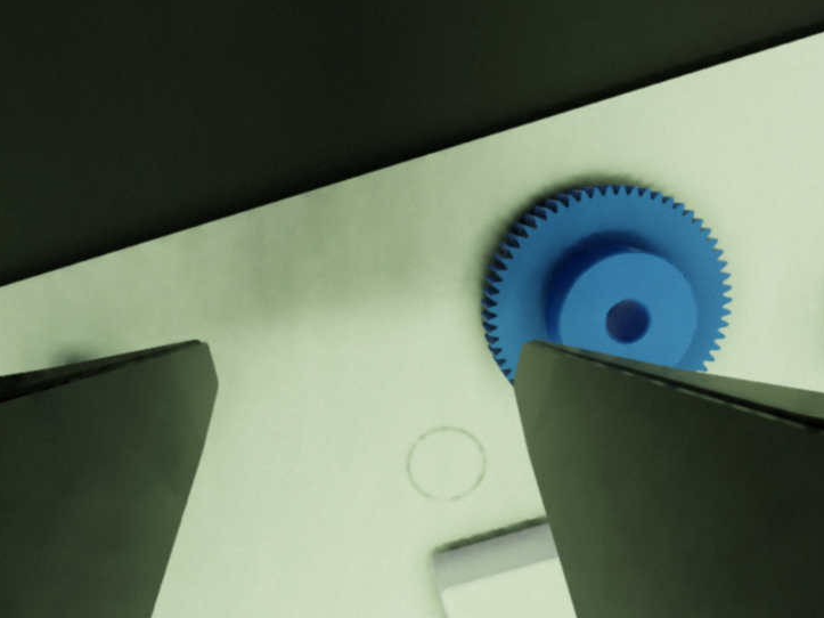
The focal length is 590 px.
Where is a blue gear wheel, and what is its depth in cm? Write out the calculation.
Pixel: (606, 244)
Edge pixels: (482, 290), (728, 272)
Apparent size = √((728 - 482)² + (290 - 272)²) = 247 px
Actual size ≈ 6.1 cm
Distance from the camera = focal length · actual size / apparent size = 590 · 6.1 / 247 = 14.6 cm
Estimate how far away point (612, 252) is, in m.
0.138
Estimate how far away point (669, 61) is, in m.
0.154
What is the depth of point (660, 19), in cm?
15.2
